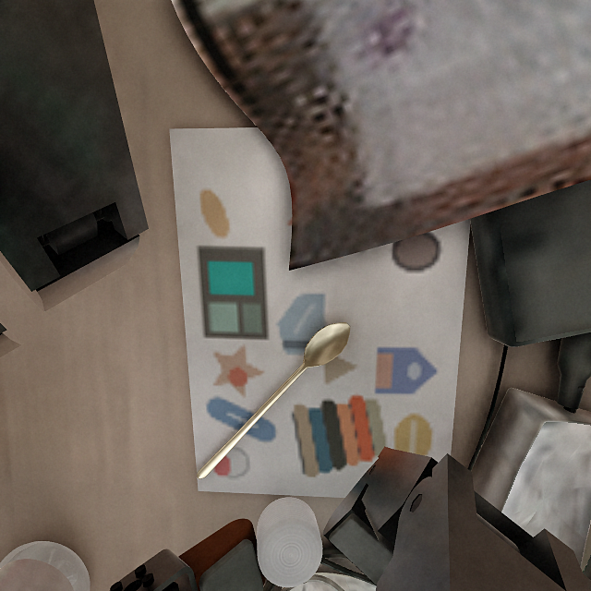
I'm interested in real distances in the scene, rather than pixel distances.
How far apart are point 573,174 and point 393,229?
0.078 metres

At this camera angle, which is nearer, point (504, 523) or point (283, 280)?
point (504, 523)

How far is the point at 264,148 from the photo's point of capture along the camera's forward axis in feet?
0.620

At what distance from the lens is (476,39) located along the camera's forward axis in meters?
0.153

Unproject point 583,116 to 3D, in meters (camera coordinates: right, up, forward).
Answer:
(0.124, 0.077, 0.143)

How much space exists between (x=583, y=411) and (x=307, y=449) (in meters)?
0.168

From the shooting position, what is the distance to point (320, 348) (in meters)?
0.201

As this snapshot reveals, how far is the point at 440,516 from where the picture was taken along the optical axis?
0.214ft

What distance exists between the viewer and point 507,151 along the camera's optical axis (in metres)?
0.150

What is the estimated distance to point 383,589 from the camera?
66 mm

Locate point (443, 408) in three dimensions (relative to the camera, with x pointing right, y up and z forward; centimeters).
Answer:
(9.2, -7.0, 20.5)

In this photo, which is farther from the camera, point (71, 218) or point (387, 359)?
point (387, 359)

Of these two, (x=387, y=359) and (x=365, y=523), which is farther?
(x=387, y=359)

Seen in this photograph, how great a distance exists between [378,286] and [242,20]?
159 mm

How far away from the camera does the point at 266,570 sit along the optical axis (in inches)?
5.48

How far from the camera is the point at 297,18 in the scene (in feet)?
0.566

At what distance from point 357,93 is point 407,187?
58mm
